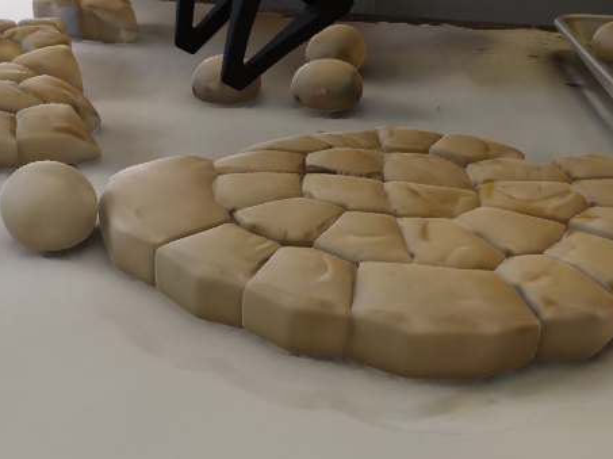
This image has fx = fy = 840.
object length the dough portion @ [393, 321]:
8.2 cm
